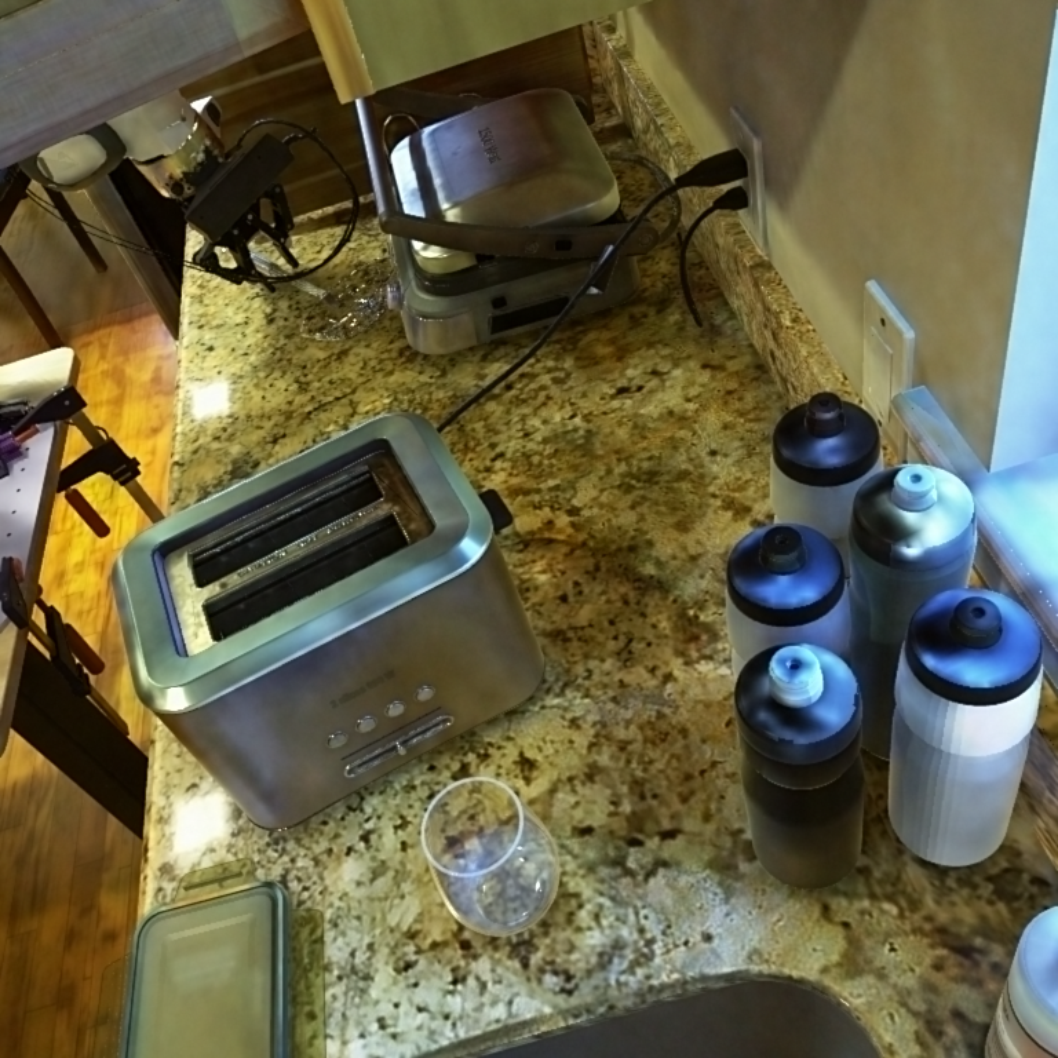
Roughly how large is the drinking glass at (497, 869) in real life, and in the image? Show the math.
Real span ≈ 10.6 cm
Edge pixels: (454, 782), (526, 928)
Apparent span = √((526 - 454)² + (928 - 782)²) = 163 px
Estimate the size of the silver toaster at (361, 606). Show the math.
Real span ≈ 24.7 cm
Edge pixels: (153, 711), (497, 539)
Apparent span = √((497 - 153)² + (711 - 539)²) = 385 px
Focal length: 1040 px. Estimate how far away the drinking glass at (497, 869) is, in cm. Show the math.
Depth = focal length · real span / apparent span = 1040 · 10.6 / 163 = 67.6 cm
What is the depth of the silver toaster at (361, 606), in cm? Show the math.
Depth = focal length · real span / apparent span = 1040 · 24.7 / 385 = 66.7 cm
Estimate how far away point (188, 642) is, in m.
0.701
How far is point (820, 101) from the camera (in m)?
0.720
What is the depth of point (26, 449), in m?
1.298
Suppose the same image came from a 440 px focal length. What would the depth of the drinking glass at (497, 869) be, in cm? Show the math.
Depth = focal length · real span / apparent span = 440 · 10.6 / 163 = 28.6 cm
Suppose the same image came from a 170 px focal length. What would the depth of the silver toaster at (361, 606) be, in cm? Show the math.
Depth = focal length · real span / apparent span = 170 · 24.7 / 385 = 10.9 cm
